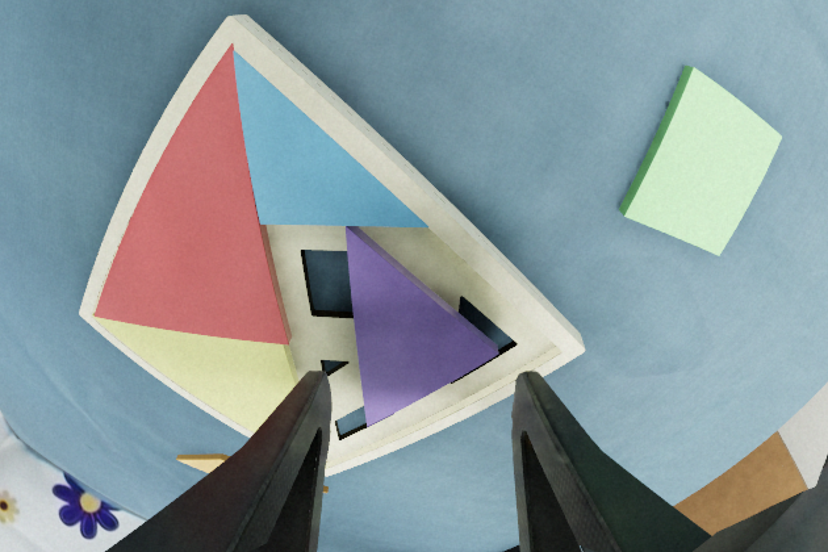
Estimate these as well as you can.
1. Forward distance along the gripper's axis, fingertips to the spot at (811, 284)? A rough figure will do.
2 centimetres.
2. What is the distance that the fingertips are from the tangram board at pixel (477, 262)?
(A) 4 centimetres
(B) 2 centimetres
A
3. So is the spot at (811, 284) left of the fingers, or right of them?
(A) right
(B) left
A
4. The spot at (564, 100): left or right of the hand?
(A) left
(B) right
B
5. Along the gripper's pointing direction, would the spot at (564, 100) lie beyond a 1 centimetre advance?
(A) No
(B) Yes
B
